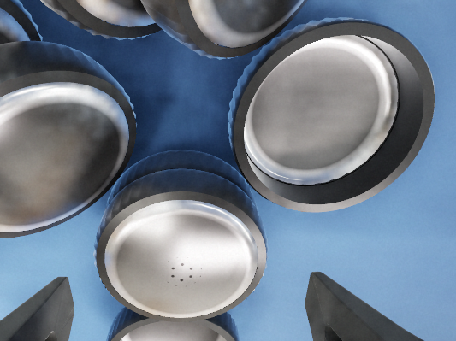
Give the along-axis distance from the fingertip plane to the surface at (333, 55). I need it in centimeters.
2.9 centimeters
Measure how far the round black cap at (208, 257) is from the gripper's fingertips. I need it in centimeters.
1.1 centimeters
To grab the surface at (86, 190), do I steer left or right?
left
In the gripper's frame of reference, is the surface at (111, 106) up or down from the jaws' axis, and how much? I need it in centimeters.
up by 5.4 centimeters
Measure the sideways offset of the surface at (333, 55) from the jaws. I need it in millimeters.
right by 43 millimeters
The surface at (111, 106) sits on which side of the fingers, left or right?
left
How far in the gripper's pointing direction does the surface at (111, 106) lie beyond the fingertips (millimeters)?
12 millimeters
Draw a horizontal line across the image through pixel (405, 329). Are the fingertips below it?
no
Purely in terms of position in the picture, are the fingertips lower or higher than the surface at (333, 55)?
lower
